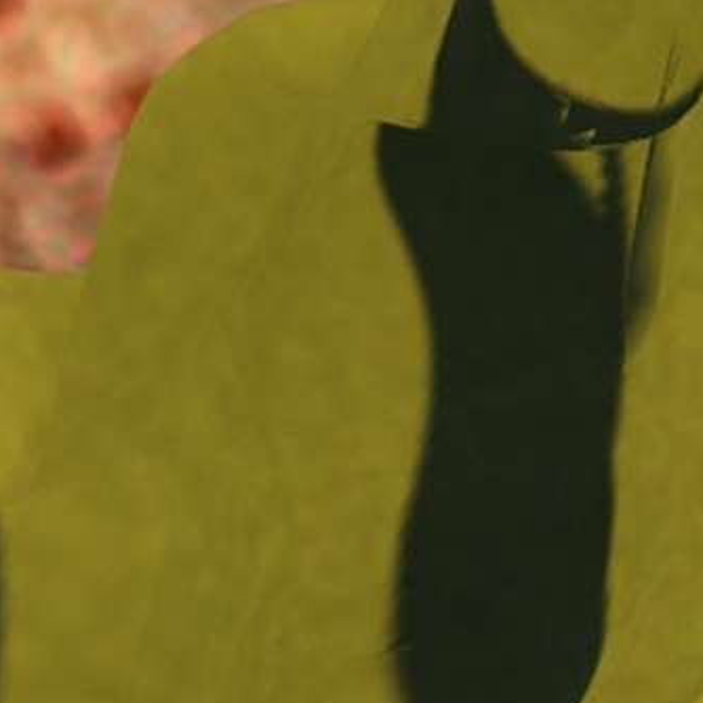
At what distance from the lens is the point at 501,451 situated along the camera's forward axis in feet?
0.39

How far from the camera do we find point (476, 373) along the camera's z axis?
11.9 centimetres

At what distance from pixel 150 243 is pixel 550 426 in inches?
1.64

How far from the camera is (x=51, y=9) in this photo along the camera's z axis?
0.13 metres

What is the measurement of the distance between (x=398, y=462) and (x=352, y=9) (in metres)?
0.04

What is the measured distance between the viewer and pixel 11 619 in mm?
95

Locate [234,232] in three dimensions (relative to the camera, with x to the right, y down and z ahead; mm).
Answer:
(-9, -9, 101)

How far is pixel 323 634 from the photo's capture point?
0.12 meters

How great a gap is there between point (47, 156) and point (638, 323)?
0.193 ft

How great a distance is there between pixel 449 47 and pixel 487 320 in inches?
0.92

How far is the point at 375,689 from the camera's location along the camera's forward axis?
0.12 metres

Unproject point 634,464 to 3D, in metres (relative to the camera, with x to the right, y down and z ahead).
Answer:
(0.024, 0.010, 0.120)

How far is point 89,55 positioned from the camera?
0.13 m

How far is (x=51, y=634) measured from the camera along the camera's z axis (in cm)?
9.7

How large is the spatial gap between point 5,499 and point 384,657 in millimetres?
36

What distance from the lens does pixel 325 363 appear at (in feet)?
0.38

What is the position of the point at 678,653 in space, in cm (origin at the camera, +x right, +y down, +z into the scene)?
(3.1, 2.8, 12.9)
